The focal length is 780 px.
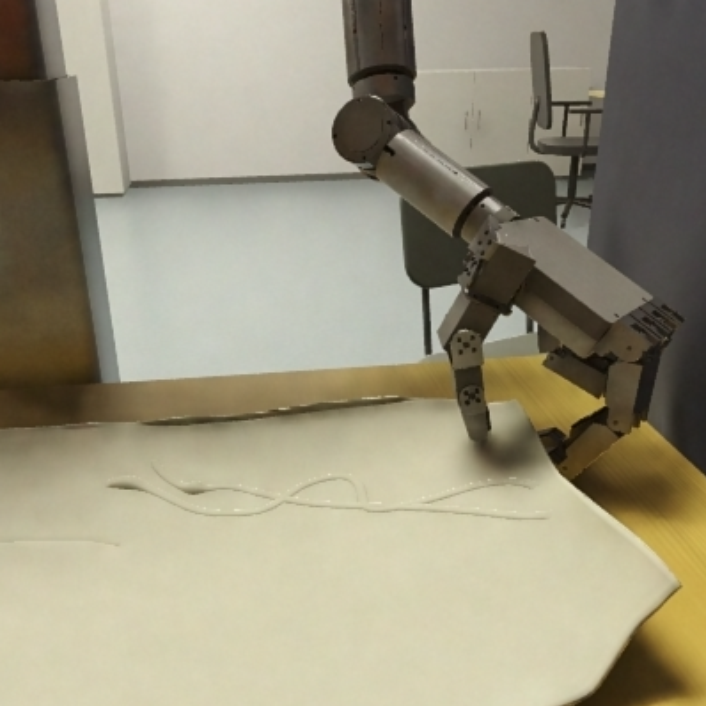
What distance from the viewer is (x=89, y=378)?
0.842m

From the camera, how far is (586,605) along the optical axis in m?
0.442

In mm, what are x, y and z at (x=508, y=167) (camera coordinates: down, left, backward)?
(-392, -330, -1687)

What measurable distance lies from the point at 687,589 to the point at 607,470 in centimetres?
15.1

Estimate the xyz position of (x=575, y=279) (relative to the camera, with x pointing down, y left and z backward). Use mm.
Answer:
(-55, -169, -598)

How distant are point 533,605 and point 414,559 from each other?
0.084 meters

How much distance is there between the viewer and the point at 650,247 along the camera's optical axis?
1.464 meters

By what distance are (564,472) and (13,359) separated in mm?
574

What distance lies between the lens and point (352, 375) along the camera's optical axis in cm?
82.6

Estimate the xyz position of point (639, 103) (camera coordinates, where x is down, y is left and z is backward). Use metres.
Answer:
(-0.489, -0.565, -1.578)

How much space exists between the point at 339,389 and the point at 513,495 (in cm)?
27.9

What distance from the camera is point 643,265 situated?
1.499 meters

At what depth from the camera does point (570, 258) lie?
24.96 inches

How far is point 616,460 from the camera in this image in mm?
652

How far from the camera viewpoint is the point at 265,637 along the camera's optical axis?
0.448 m

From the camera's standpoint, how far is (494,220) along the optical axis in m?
0.582

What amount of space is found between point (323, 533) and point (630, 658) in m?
0.210

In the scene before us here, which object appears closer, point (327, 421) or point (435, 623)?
point (435, 623)

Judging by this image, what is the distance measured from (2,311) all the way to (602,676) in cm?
66.8
